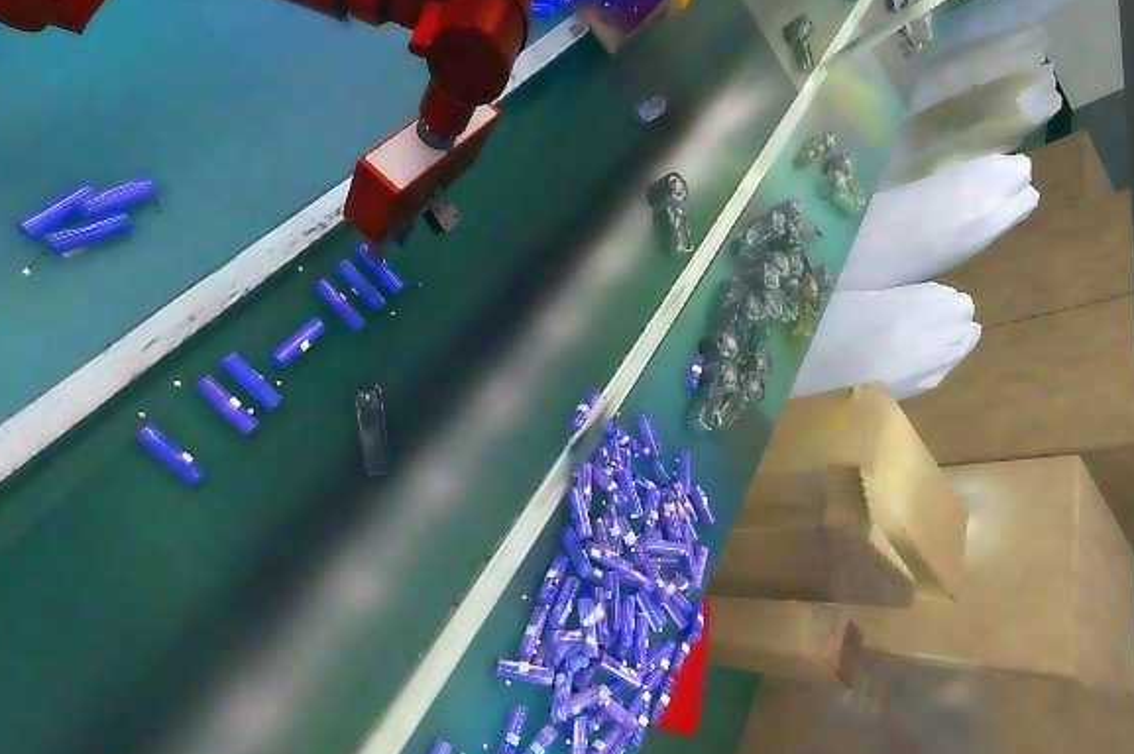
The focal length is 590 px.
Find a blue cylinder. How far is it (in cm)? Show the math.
Location: (48, 222)
Edges: (22, 233), (95, 190)
Span in the image = √((95 - 22)² + (233 - 190)²) = 85 px
Real span ≈ 6.9 cm
Distance = focal length · real span / span in the image = 590 · 6.9 / 85 = 47.9 cm
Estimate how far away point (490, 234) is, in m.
0.833
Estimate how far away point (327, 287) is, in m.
0.662
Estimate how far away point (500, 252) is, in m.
0.837
